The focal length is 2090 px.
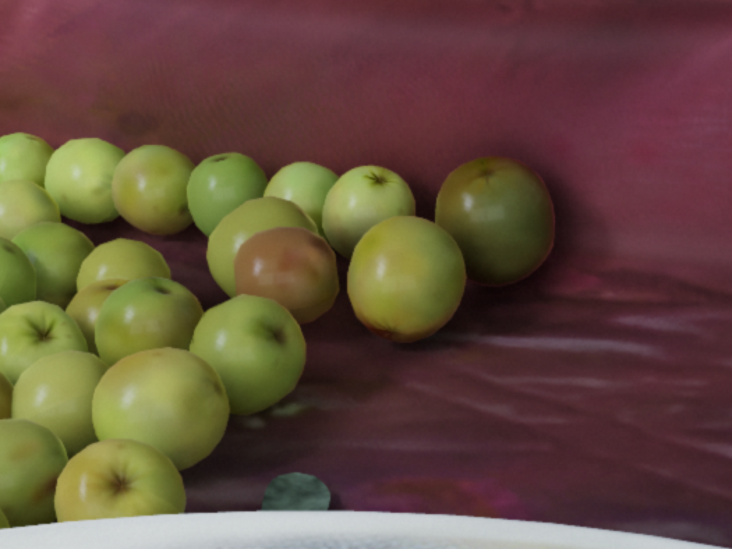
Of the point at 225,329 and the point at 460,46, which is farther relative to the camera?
the point at 460,46

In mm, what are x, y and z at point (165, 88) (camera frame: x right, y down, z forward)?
(-73, -67, 758)

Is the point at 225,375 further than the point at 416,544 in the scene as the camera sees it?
Yes

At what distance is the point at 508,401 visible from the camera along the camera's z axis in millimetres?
622

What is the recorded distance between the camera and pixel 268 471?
0.596 metres

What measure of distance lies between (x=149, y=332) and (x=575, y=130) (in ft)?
0.537

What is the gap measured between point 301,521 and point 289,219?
0.451 meters

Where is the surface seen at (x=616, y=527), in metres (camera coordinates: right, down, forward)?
(0.067, 0.067, 0.555)

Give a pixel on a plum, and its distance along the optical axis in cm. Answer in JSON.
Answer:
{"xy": [152, 194], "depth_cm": 73.4}

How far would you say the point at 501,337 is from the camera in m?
0.660

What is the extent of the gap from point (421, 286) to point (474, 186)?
0.046 meters

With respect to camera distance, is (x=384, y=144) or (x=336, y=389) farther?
(x=384, y=144)

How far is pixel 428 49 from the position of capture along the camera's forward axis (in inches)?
27.38

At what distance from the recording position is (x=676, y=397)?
61.6 centimetres

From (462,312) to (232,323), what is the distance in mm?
99

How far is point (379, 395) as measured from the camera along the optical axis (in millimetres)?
632

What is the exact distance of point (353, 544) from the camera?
0.221 meters

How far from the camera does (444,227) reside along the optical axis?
2.218 feet
